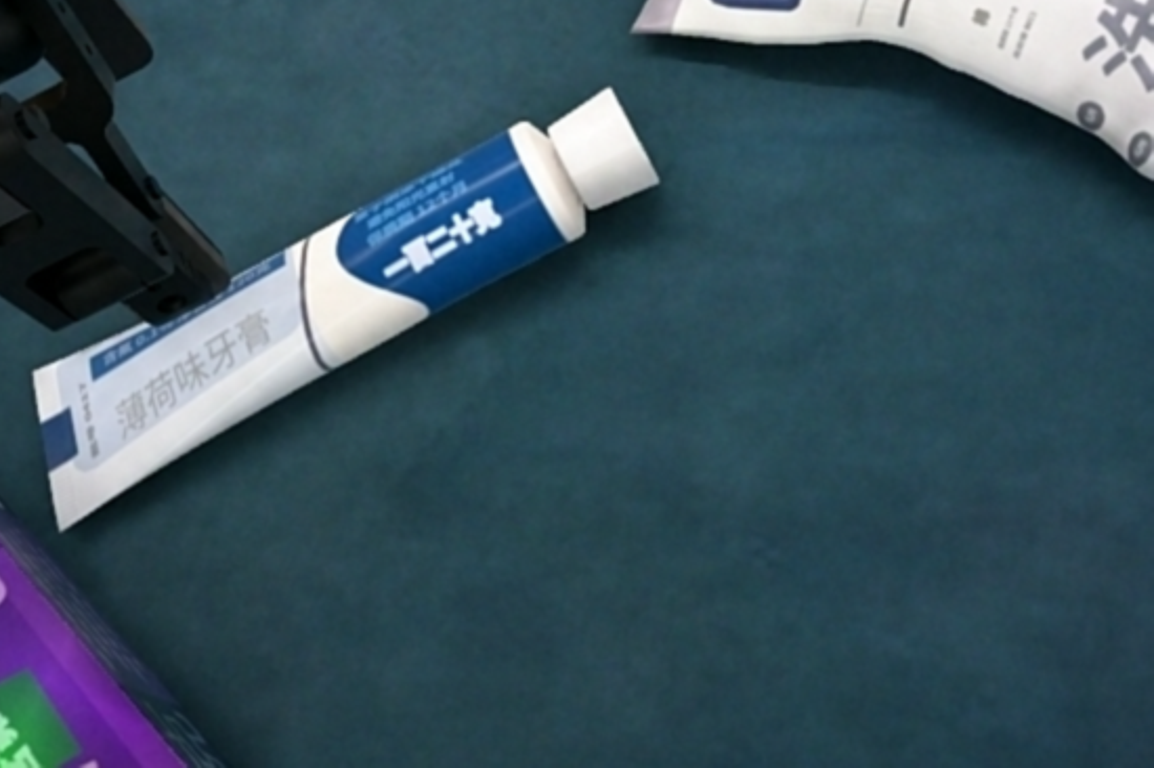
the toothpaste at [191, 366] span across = 0.039m.
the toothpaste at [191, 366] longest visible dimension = 0.177m.
